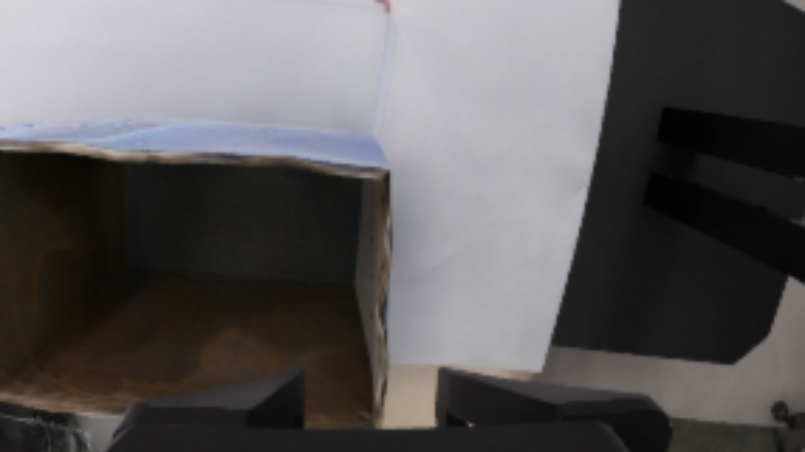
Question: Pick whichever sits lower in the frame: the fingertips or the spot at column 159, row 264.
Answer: the fingertips

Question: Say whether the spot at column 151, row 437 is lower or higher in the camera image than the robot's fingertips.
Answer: lower

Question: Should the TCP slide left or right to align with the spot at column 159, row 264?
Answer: left

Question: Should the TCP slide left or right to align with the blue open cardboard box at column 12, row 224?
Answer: left

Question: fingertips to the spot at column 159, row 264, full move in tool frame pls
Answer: 11.7 cm to the left, then 1.8 cm down, then 19.7 cm forward

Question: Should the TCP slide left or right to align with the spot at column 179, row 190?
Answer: left

